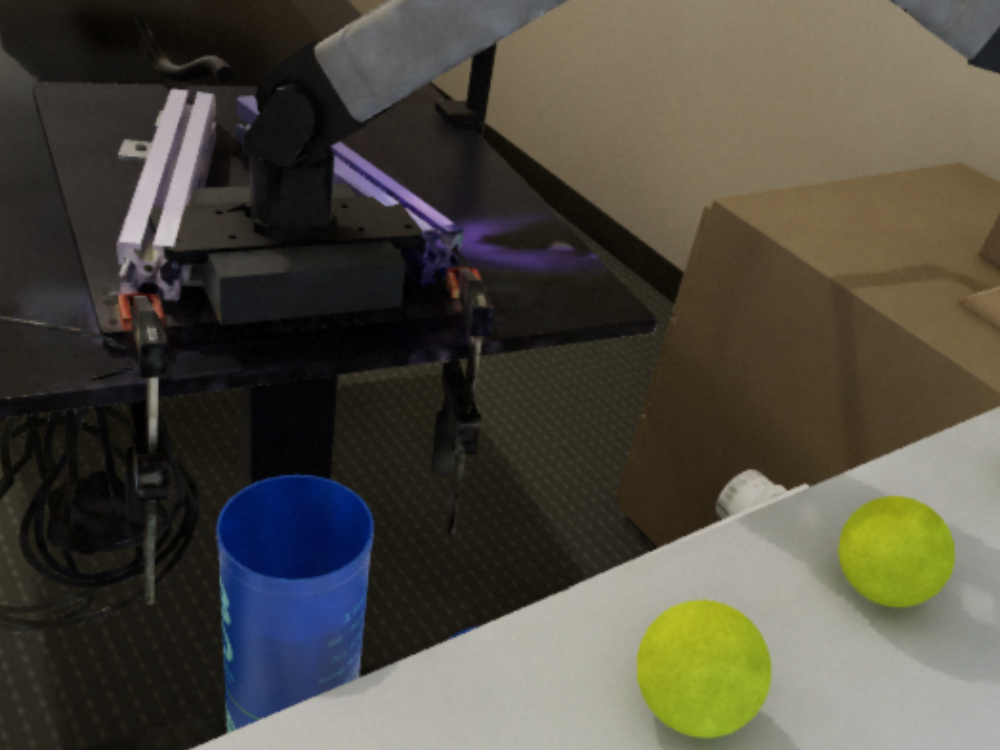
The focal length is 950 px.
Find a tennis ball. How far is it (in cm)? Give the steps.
Location: (886, 546)
Opposite edges: (837, 551), (954, 551)
Apparent size = 954 − 837 = 117 px
Physical size ≈ 6.4 cm
Distance from the camera = focal length × physical size ÷ apparent size = 950 × 6.4 ÷ 117 = 52.0 cm
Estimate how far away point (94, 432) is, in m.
0.77
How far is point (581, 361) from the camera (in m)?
2.15
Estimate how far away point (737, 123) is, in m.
2.15
